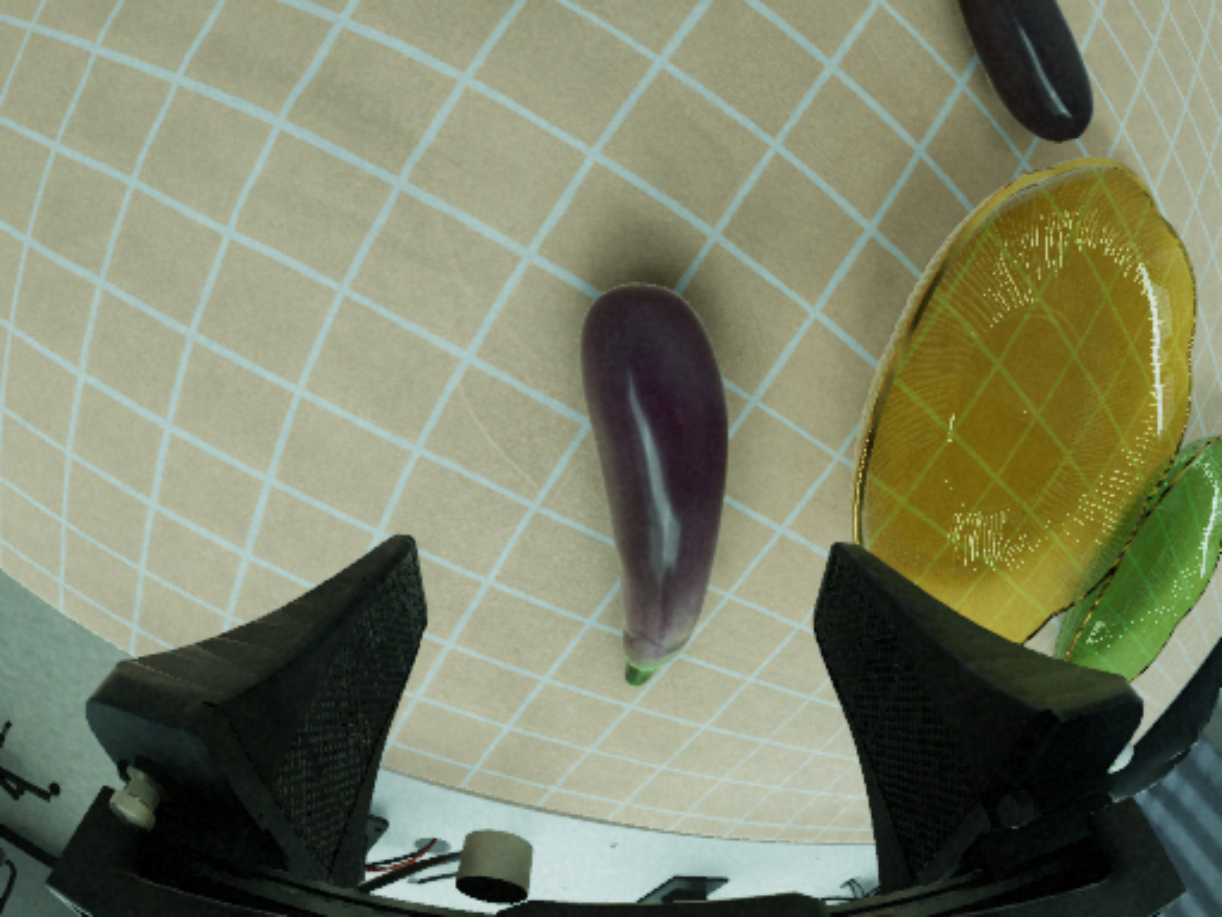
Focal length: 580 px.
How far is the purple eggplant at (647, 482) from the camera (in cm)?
18.7
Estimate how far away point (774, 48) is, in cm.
15.6
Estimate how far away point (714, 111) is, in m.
0.164
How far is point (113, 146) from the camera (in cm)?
12.9
